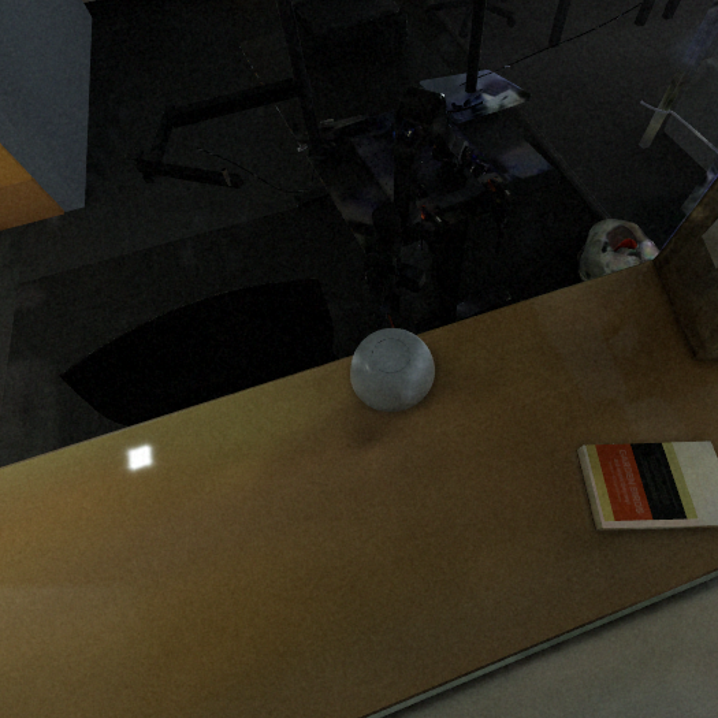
From where the picture was taken, the bowl at pixel (383,359) is about 0.801 m away.
The distance from the camera to the book at pixel (629,480) is 0.698 m.
The range from the camera to the surface at (372,479) is 0.782 m.
The surface at (586,532) has a depth from the camera of 0.705 m.
The camera is separated from the surface at (19,560) by 0.797 m.
In camera coordinates, the surface at (539,677) has a depth of 0.570 m.
In camera coordinates, the surface at (268,100) has a depth of 1.085 m.
The estimated distance from the book at pixel (629,480) to the bowl at pixel (383,359) is 0.453 m.
